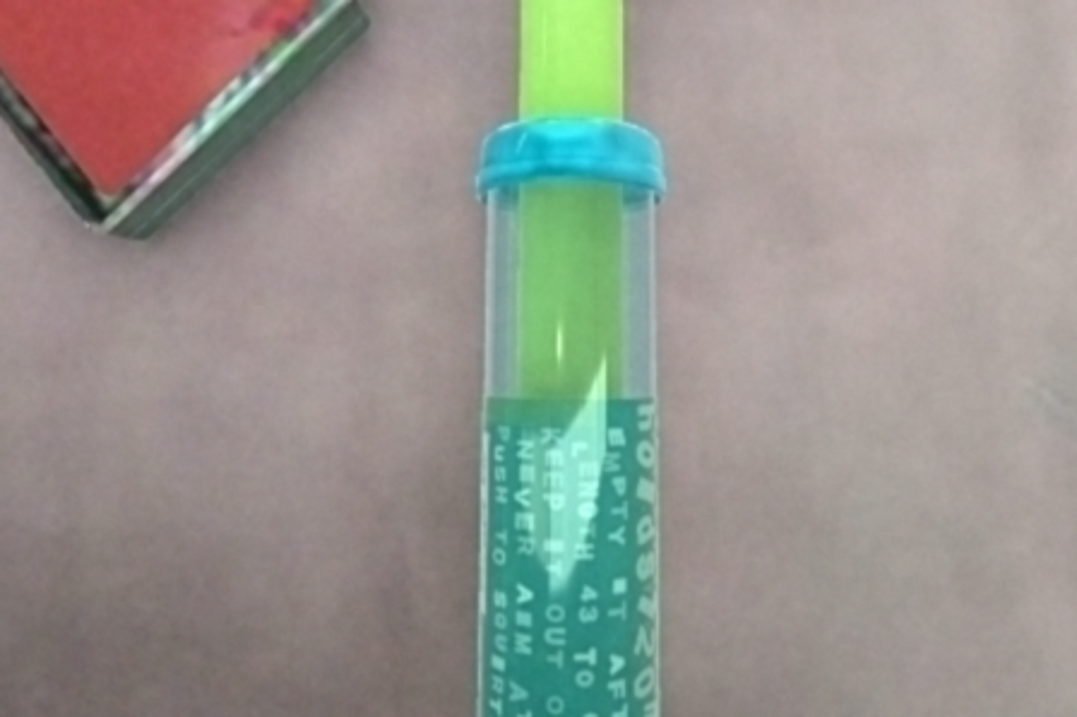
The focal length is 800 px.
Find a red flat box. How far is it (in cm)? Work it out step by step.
Location: (332, 56)
Endpoints: (138, 240), (369, 14)
Apparent size = sqrt((369 - 138)**2 + (240 - 14)**2) = 323 px
Physical size ~ 7.7 cm
Distance from the camera = focal length * physical size / apparent size = 800 * 7.7 / 323 = 19.1 cm
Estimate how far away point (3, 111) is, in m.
0.18
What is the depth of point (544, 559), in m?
0.12
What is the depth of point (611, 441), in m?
0.12
